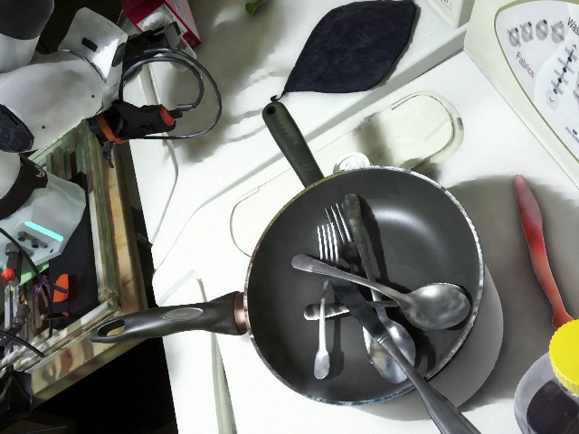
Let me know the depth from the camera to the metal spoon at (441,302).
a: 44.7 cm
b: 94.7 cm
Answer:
a
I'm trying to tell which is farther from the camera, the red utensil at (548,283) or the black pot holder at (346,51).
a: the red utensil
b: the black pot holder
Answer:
b
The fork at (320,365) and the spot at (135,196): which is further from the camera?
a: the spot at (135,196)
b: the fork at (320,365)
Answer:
a
